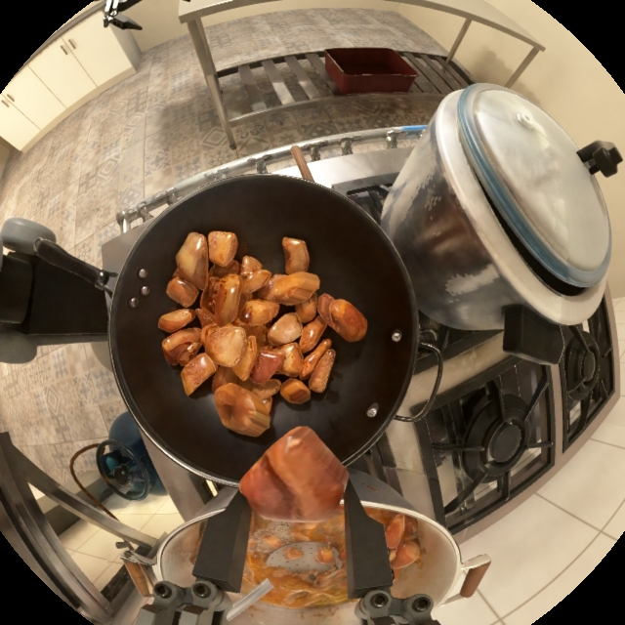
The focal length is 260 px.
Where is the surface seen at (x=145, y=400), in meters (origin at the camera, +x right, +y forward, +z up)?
(-0.194, 0.250, -0.102)

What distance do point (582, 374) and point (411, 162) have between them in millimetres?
631

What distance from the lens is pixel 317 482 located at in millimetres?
83

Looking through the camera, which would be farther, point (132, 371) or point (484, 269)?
point (132, 371)

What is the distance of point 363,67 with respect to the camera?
111.5 cm

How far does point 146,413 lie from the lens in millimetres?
242

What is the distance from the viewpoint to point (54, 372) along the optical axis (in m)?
1.047

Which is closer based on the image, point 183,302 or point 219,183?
point 219,183

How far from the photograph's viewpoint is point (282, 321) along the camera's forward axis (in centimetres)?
30.5

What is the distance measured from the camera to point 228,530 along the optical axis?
0.068 metres

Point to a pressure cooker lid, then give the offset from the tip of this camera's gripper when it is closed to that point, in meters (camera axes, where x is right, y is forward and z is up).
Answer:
[503,124], offset (0.159, 0.023, 0.228)

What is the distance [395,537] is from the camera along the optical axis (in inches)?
9.79

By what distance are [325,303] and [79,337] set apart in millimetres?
653

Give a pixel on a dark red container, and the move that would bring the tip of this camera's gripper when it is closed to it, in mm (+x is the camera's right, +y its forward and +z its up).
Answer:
[354,78], offset (227, 857, 1286)

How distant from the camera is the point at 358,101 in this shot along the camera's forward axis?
44.05 inches

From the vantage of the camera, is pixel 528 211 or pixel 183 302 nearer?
pixel 528 211

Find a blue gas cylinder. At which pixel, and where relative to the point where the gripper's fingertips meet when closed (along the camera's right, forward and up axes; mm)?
[139,462], offset (-504, 459, -365)

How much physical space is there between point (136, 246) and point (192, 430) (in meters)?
0.224

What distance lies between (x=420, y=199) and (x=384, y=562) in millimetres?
244

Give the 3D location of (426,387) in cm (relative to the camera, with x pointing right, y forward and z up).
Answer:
(16.6, 34.8, -10.9)

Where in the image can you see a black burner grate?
(467, 522)
